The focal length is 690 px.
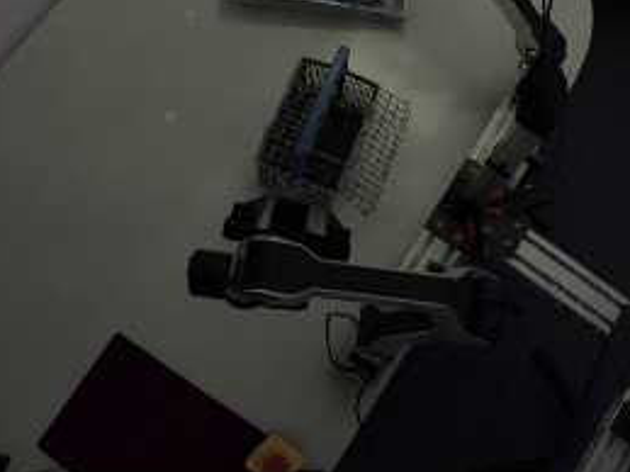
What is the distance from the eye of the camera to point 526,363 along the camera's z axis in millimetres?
1916

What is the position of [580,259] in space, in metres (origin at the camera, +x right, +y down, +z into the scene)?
(0.818, 0.072, 2.011)

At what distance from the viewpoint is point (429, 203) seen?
123.7 cm

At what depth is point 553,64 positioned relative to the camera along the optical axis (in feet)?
2.514

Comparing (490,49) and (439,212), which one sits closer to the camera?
(439,212)

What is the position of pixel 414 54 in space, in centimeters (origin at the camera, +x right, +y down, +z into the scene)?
(20.3, -35.4, 131.9)

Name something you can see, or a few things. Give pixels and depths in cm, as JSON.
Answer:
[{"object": "desk mat", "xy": [113, 409], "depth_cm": 110.0}, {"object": "stop button", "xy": [278, 453], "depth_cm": 102.4}, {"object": "grey cutlery basket", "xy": [312, 122], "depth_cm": 102.9}]

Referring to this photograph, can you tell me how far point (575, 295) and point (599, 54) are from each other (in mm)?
1381

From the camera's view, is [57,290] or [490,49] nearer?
[57,290]

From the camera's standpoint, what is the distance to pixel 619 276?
200.4cm

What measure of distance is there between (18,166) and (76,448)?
0.540 m

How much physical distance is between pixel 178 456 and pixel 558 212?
143.6cm

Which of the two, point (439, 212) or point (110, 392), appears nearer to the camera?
point (110, 392)

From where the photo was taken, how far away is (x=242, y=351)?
45.06 inches

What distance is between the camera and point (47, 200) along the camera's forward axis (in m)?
1.193

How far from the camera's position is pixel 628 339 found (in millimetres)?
1147

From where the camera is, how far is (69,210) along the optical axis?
1191 mm

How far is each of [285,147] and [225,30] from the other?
1.080 ft
